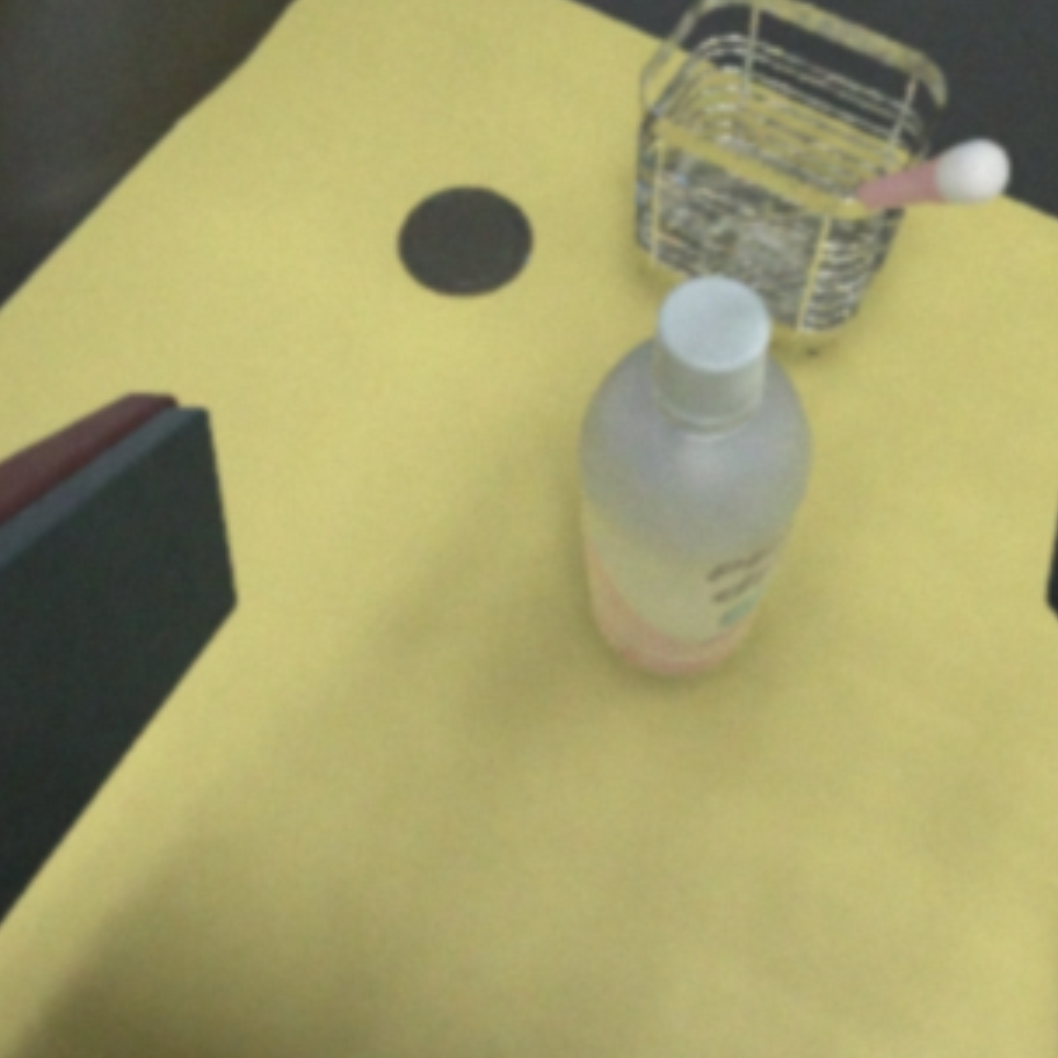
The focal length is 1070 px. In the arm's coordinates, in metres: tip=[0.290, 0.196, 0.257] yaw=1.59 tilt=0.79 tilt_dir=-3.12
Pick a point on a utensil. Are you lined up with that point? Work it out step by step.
Utensil: pixel (986, 165)
Going straight down, the gripper lands at: (627, 827)
Offset right in the image: about 0.106 m
Offset up in the image: about 0.174 m
Image right, in the arm's axes = (cos(yaw), sin(yaw)) = (cos(1.59), sin(1.59)) = (-0.019, 1.000)
Image up, in the arm's axes = (-sin(yaw), cos(yaw)) = (-1.000, -0.019)
Move = offset right * image right + offset up * image up = 0.106 * (-0.019, 1.000) + 0.174 * (-1.000, -0.019) = (-0.176, 0.103) m
Target = tip + move = (0.290, 0.196) + (-0.176, 0.103) = (0.114, 0.299) m
Length of the move = sqrt((-0.176)^2 + 0.103^2) = 0.204 m
Lined up (within 0.02 m)? 0.204 >= 0.02, so no
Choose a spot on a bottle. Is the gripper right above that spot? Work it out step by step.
Bottle: pixel (669, 513)
Going straight down, the gripper lands at: (627, 827)
Offset right in the image: about 0.009 m
Offset up in the image: about 0.058 m
Image right, in the arm's axes = (cos(yaw), sin(yaw)) = (cos(1.59), sin(1.59)) = (-0.019, 1.000)
Image up, in the arm's axes = (-sin(yaw), cos(yaw)) = (-1.000, -0.019)
Move = offset right * image right + offset up * image up = 0.009 * (-0.019, 1.000) + 0.058 * (-1.000, -0.019) = (-0.058, 0.008) m
Target = tip + move = (0.290, 0.196) + (-0.058, 0.008) = (0.232, 0.204) m
Length of the move = sqrt((-0.058)^2 + 0.008^2) = 0.059 m
Lined up (within 0.02 m)? 0.059 >= 0.02, so no
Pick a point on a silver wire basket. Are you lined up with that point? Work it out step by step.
Silver wire basket: pixel (837, 266)
Going straight down, the gripper lands at: (627, 827)
Offset right in the image: about 0.093 m
Offset up in the image: about 0.241 m
Image right, in the arm's axes = (cos(yaw), sin(yaw)) = (cos(1.59), sin(1.59)) = (-0.019, 1.000)
Image up, in the arm's axes = (-sin(yaw), cos(yaw)) = (-1.000, -0.019)
Move = offset right * image right + offset up * image up = 0.093 * (-0.019, 1.000) + 0.241 * (-1.000, -0.019) = (-0.243, 0.088) m
Target = tip + move = (0.290, 0.196) + (-0.243, 0.088) = (0.047, 0.284) m
Length of the move = sqrt((-0.243)^2 + 0.088^2) = 0.258 m
Lined up (within 0.02 m)? 0.258 >= 0.02, so no
